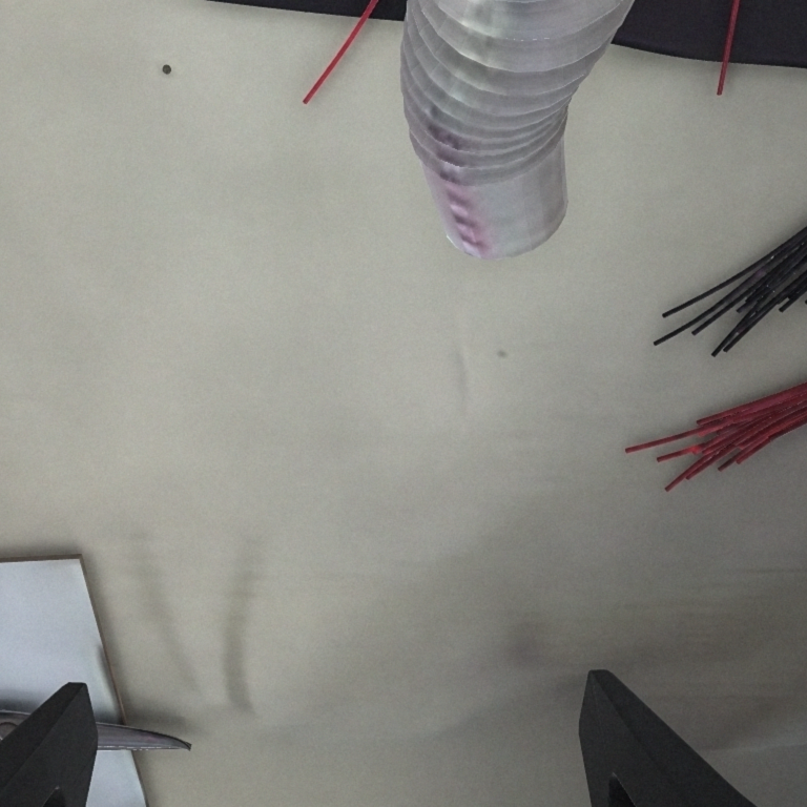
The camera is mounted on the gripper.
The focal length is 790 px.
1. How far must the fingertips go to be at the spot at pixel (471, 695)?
Close to 152 mm.
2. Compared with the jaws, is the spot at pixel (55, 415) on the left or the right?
I'm going with left.
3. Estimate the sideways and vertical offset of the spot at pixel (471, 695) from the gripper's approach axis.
Shift 41 mm to the right and 109 mm down.
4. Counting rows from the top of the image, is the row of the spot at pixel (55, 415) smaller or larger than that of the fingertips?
The row number is smaller for the spot at pixel (55, 415).
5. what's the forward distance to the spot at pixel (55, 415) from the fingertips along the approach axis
About 106 mm, forward only.
